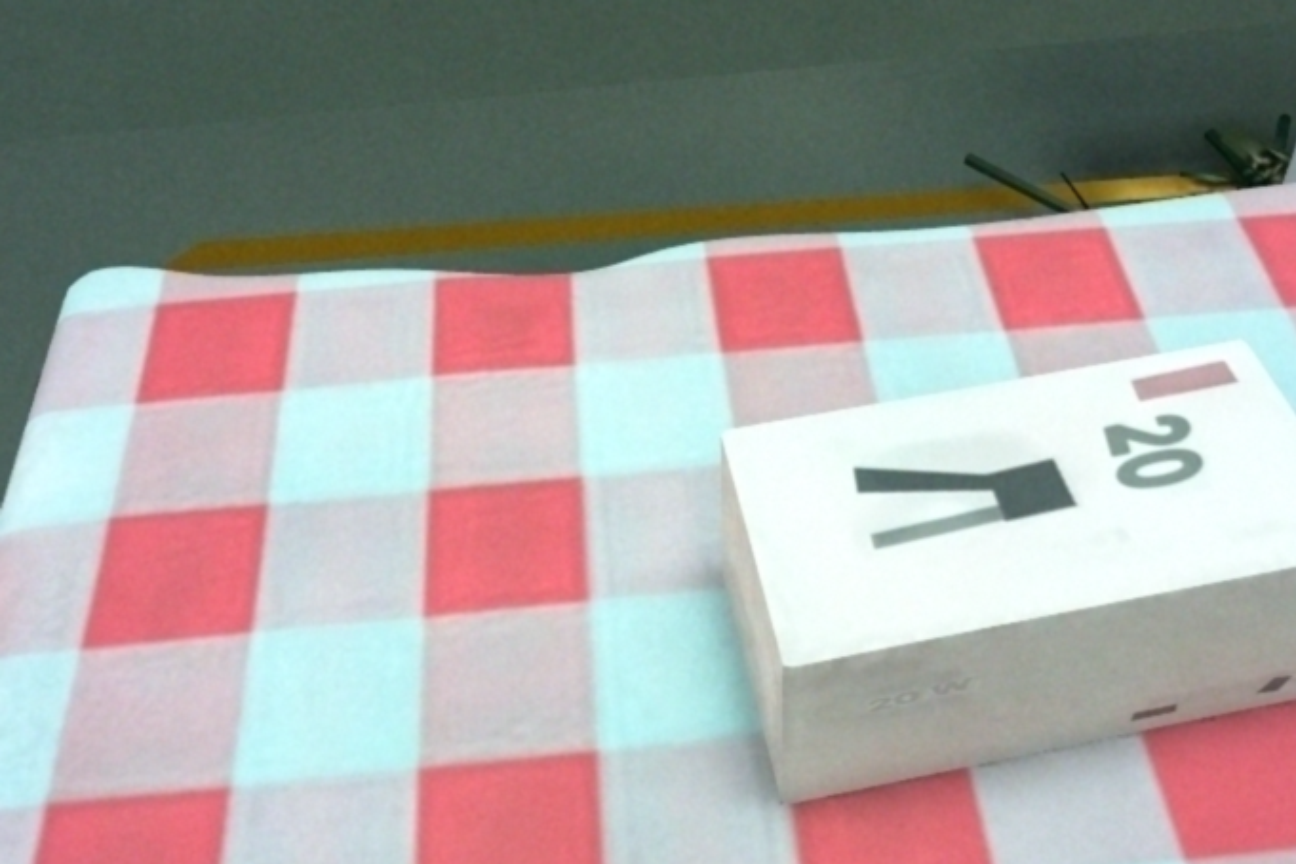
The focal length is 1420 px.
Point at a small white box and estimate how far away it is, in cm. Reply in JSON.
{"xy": [1137, 606], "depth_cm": 27.7}
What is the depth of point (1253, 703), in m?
0.316
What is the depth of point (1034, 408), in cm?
30.6
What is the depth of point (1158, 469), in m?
0.295
